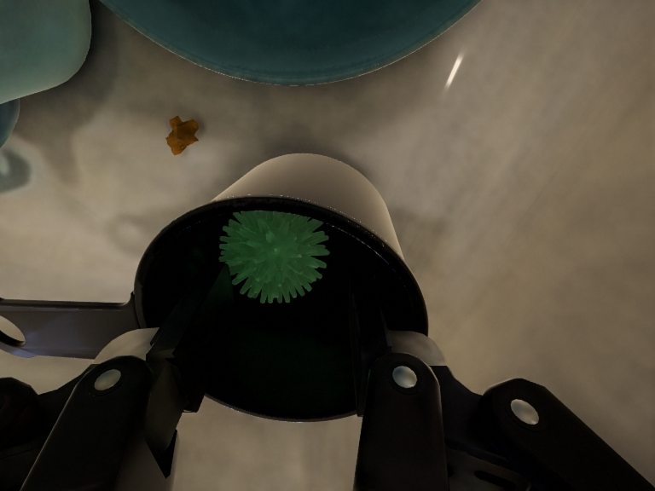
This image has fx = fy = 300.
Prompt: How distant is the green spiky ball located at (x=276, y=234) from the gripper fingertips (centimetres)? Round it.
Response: 2 cm

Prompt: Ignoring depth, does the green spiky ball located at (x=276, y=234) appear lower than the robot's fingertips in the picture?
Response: no

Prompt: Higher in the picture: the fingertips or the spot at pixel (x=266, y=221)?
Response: the spot at pixel (x=266, y=221)

